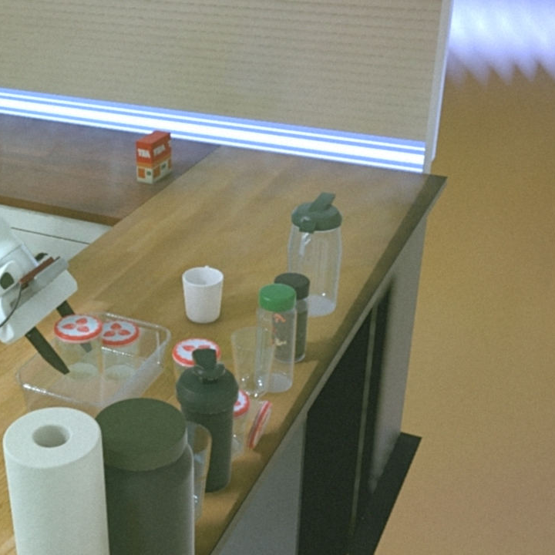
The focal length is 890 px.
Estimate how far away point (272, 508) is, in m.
1.82
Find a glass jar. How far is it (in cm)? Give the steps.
Pixel: (88, 370)
Edges: (62, 360), (100, 358)
Apparent span = √((100 − 62)² + (360 − 358)²) = 38 px
True span ≈ 6.5 cm
Depth = focal length × true span ÷ apparent span = 890 × 6.5 ÷ 38 = 152.2 cm
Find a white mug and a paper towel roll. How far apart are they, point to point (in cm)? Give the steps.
White mug: pixel (208, 304), depth ≈ 178.1 cm
Paper towel roll: pixel (46, 523), depth ≈ 102.9 cm
Difference across the image ≈ 32.8 cm
Depth difference = 178.1 − 102.9 = 75.2 cm
Distance = √(difference across the image² + depth difference²) = √(32.8² + 75.2²) = 82.0 cm
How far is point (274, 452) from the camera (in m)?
1.44
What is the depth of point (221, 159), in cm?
264.9
